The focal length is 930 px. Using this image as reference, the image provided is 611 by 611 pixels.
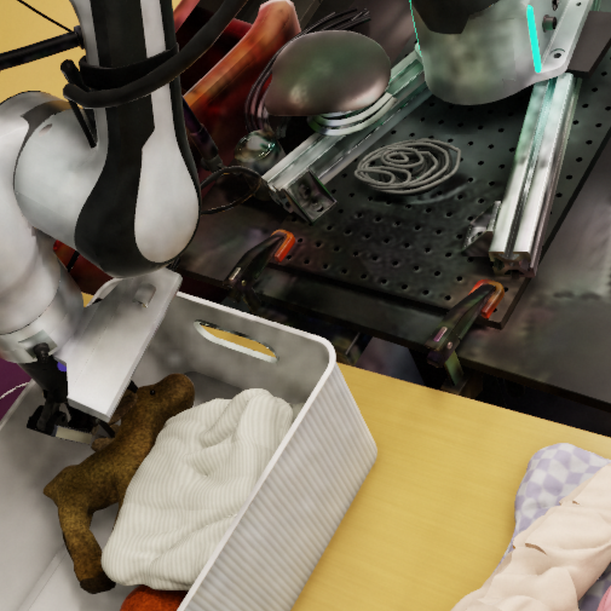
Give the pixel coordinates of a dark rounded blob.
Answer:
(335,57)

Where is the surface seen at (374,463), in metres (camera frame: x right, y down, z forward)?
(0.066, 0.151, 0.887)

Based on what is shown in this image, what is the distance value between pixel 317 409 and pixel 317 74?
474 mm

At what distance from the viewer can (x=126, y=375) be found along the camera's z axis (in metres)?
0.727

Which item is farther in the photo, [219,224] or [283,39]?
[283,39]

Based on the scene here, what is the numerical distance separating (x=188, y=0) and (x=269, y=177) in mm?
576

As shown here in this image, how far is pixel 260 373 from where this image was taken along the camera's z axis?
92.6cm

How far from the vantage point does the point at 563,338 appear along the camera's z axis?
2.887 feet

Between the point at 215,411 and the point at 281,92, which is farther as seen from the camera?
the point at 281,92

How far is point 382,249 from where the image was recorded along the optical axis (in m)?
1.012

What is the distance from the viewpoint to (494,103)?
1.090m

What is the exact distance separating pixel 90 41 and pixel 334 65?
53.7cm

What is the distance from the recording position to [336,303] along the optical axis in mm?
1005

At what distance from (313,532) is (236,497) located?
8.0 centimetres

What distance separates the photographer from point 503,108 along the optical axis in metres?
1.080

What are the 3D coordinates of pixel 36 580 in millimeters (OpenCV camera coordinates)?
(-276, 282, 938)

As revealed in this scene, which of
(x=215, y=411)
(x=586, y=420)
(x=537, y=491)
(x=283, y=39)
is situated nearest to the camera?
(x=537, y=491)

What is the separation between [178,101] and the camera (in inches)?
25.02
